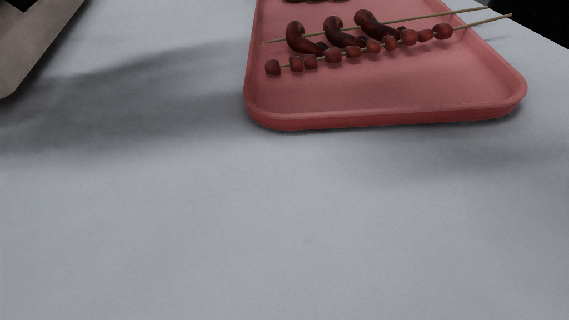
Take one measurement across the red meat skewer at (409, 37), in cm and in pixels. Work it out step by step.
Real span ~ 24.1 cm
Endpoints: (265, 70), (511, 15)
Span in pixels = sqrt((511 - 265)**2 + (70 - 15)**2) = 252 px
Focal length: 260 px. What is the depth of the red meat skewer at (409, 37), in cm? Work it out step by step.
Depth = focal length * real span / span in pixels = 260 * 24.1 / 252 = 24.9 cm
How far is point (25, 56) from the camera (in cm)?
25.9
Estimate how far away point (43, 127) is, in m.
0.220
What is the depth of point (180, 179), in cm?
17.4
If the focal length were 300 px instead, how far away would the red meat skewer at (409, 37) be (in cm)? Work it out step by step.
Depth = focal length * real span / span in pixels = 300 * 24.1 / 252 = 28.7 cm
